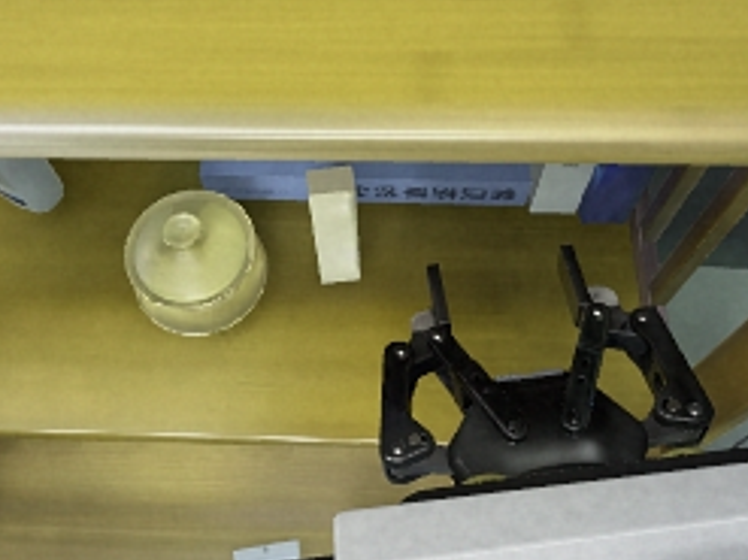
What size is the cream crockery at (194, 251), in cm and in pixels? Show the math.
Real span ≈ 7.8 cm
Edge pixels: (137, 251), (247, 251)
Span in the image = 247 − 137 = 110 px
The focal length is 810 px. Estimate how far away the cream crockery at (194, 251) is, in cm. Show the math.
Distance = focal length × real span ÷ span in the image = 810 × 7.8 ÷ 110 = 57.4 cm
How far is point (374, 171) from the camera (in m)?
0.62
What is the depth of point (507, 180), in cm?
61.4
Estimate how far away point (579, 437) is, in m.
0.34
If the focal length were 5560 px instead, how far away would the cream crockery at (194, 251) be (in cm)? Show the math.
Distance = focal length × real span ÷ span in the image = 5560 × 7.8 ÷ 110 = 394.3 cm
